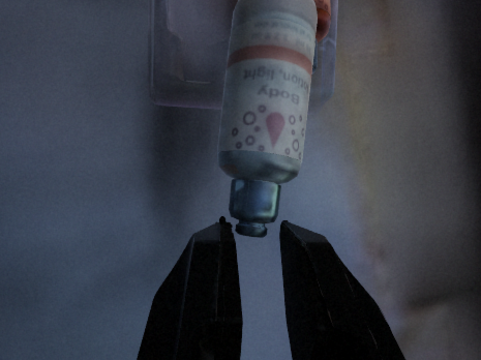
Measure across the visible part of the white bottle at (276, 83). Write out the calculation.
Real span ≈ 2.7 cm
Opposite edges: (225, 77), (310, 87)
Span in pixels = √((310 - 225)² + (87 - 77)²) = 86 px
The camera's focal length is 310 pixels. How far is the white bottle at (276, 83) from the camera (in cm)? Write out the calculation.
Depth = focal length · real span / span in pixels = 310 · 2.7 / 86 = 9.7 cm
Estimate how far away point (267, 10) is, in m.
0.09
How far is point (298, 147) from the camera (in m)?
0.10
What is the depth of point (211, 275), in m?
0.07
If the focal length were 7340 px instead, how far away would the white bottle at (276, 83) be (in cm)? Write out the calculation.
Depth = focal length · real span / span in pixels = 7340 · 2.7 / 86 = 230.4 cm
